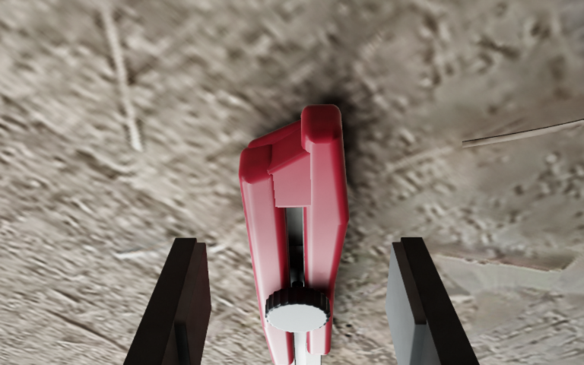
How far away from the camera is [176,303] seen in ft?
0.46

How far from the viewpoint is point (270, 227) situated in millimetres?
175

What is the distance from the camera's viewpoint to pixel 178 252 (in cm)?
16.1

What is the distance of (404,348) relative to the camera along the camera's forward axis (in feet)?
0.49

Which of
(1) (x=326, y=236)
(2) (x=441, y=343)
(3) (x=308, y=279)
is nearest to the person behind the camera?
(2) (x=441, y=343)

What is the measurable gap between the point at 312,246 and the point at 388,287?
0.03 metres

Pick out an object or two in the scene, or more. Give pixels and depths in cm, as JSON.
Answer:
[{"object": "red utility knife", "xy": [293, 183], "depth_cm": 16.0}]

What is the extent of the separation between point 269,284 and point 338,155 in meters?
0.07

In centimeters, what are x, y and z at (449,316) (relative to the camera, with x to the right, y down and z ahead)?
(4.0, 3.4, 13.7)

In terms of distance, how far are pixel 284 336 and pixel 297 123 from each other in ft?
0.36

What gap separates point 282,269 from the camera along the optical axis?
0.19 m

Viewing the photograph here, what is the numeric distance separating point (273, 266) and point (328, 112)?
0.219ft

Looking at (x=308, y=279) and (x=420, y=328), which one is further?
(x=308, y=279)

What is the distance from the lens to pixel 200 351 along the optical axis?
0.519 ft

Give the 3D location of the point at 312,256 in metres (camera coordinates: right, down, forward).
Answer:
(0.007, 0.026, 0.187)

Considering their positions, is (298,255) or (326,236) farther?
(298,255)

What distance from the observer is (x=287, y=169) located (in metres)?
0.15

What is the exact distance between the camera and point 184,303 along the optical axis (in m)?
0.14
